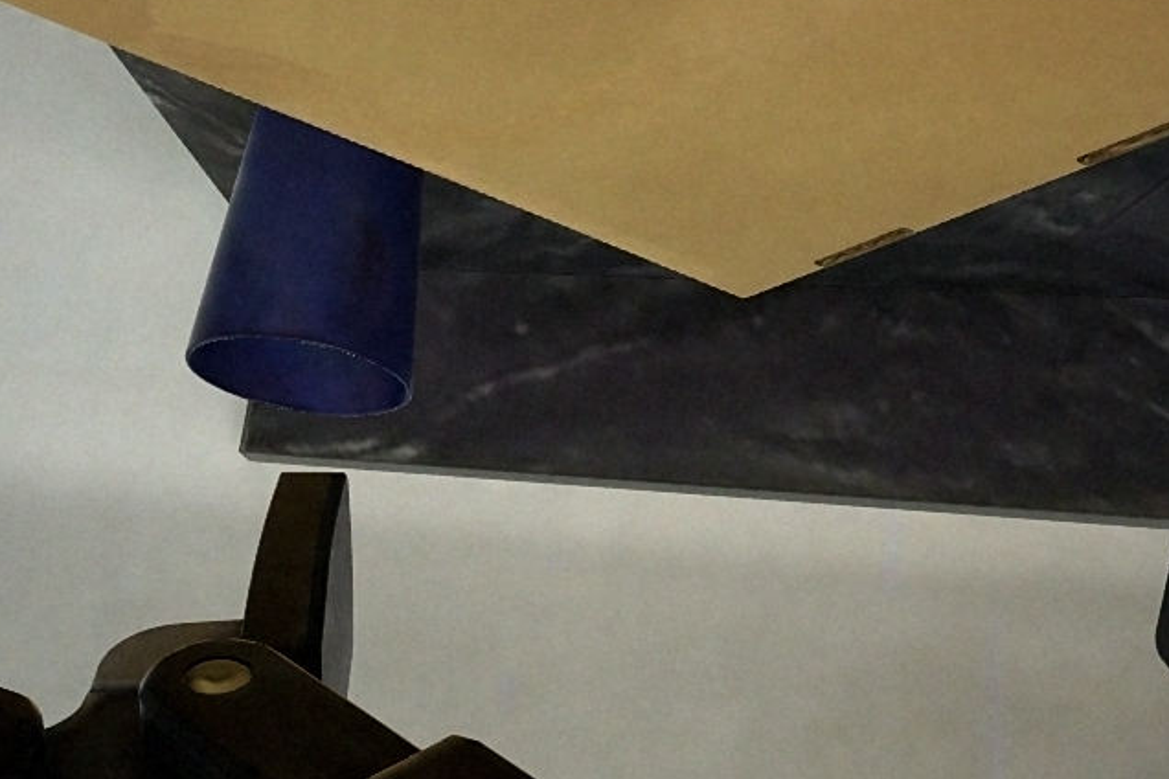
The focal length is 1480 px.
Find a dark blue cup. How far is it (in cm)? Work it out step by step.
Pixel: (285, 320)
Endpoints: (218, 242), (417, 300)
Size in pixels = sqrt((417 - 218)^2 + (300 - 242)^2) = 207 px
True size ≈ 7.3 cm
Distance from the camera = focal length * true size / size in pixels = 1480 * 7.3 / 207 = 52.2 cm
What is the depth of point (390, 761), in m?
0.100
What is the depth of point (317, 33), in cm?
38.0
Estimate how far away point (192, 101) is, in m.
0.591
